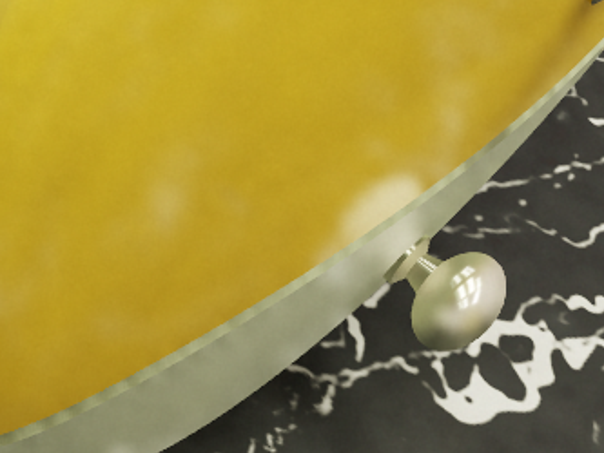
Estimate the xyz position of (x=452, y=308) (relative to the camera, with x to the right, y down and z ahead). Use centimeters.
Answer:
(2.8, 1.5, 25.2)

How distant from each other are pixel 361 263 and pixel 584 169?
0.182m

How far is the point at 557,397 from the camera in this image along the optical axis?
333 millimetres

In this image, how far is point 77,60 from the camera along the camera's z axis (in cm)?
12.0

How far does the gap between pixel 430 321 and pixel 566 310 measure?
10.9cm

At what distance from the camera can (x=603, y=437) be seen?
1.079ft

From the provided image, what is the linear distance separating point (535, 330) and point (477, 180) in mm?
93

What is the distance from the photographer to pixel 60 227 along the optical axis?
0.449ft

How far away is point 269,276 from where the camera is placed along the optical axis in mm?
192

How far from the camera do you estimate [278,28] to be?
136 mm

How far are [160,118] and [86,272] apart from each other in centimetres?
2.3

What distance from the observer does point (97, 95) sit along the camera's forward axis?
124 mm

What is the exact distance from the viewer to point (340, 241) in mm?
206

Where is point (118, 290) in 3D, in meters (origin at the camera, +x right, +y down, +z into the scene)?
(-0.021, 0.007, 0.157)

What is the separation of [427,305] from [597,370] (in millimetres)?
105

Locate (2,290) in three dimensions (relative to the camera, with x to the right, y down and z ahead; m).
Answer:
(-0.031, 0.007, 0.140)

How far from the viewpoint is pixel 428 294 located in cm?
25.5
